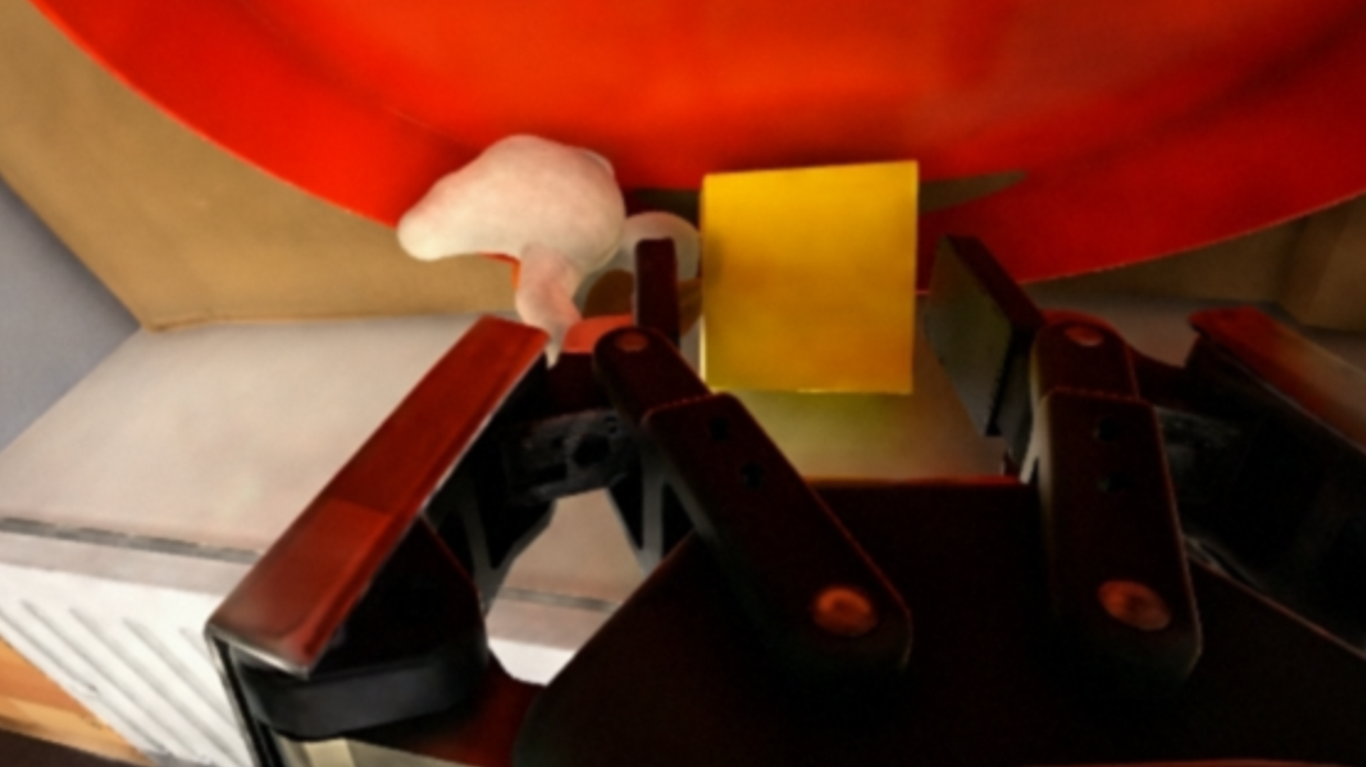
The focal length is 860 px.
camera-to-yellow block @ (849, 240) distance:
6.1 inches
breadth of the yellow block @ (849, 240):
1.5 inches
